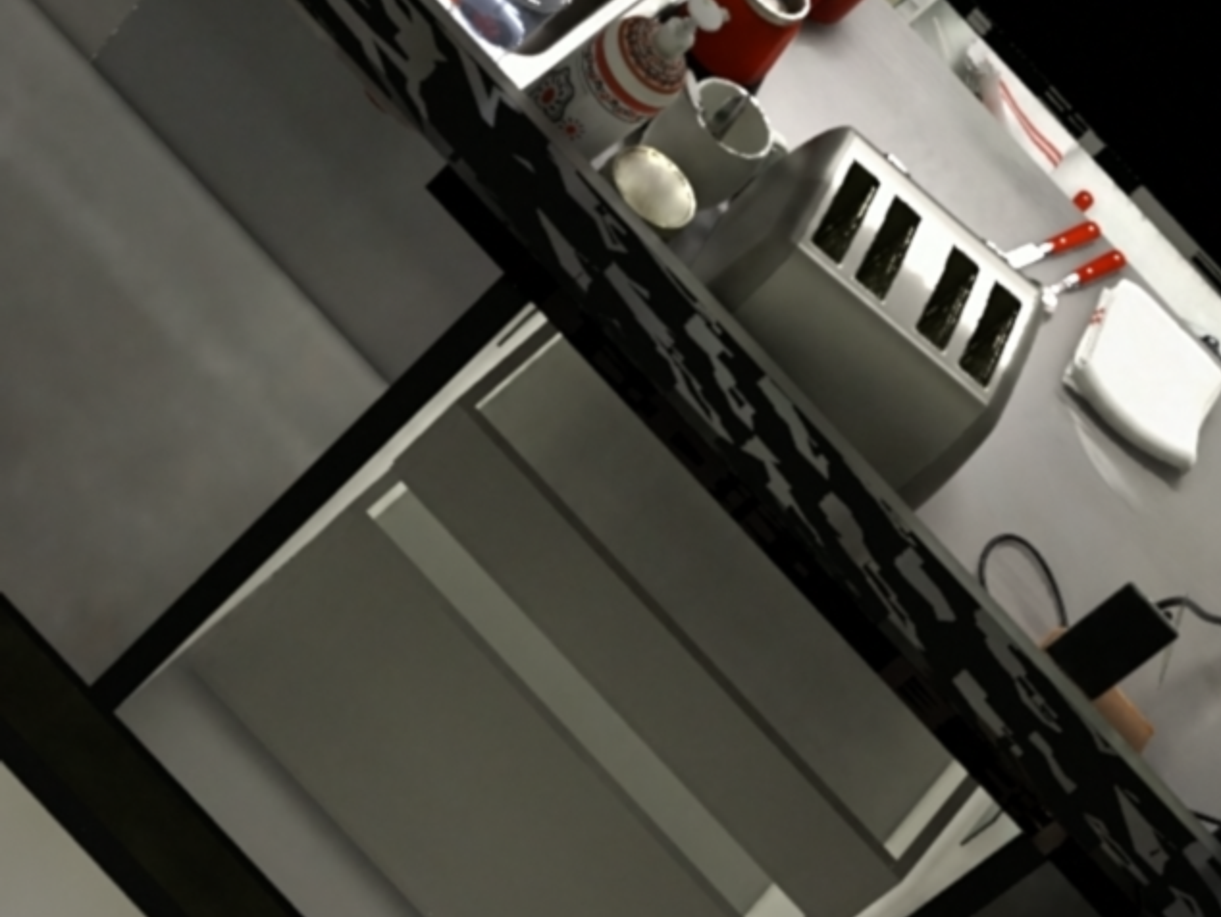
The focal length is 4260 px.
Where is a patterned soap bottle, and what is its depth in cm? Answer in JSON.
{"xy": [632, 68], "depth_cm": 364.7}
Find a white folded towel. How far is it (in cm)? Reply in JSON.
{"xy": [1133, 363], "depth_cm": 411.4}
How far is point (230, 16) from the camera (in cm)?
458.1
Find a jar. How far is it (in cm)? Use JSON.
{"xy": [663, 199], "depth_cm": 371.2}
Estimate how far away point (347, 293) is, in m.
4.68
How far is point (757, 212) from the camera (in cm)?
375.9
